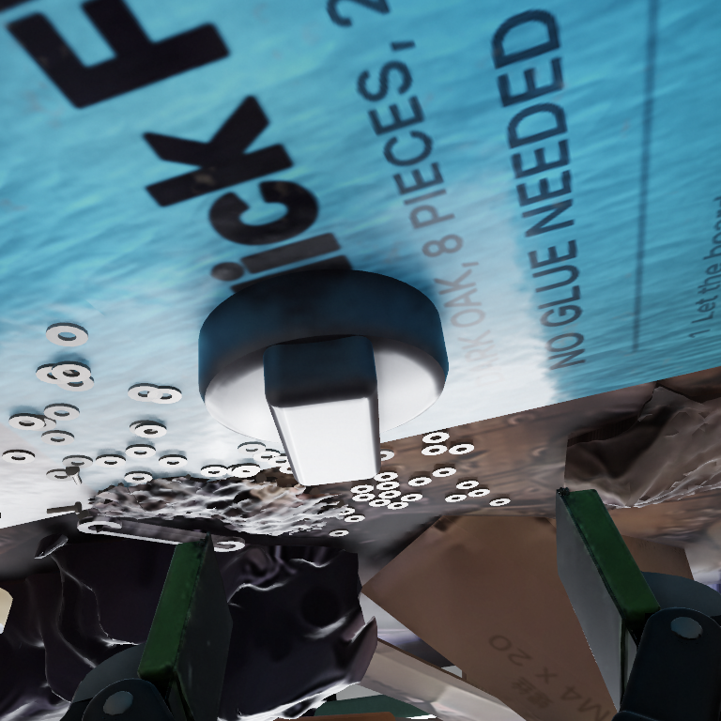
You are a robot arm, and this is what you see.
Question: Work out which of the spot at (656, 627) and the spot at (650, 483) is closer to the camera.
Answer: The spot at (656, 627).

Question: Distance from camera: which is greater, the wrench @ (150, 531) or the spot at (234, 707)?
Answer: The spot at (234, 707).

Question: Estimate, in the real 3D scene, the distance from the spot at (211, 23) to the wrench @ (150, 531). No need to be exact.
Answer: Roughly 8 in.

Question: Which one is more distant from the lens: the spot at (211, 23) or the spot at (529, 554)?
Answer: The spot at (529, 554).

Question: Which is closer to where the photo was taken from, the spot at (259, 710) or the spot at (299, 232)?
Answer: The spot at (299, 232).

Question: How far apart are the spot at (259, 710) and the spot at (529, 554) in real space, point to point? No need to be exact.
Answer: Roughly 6 in.

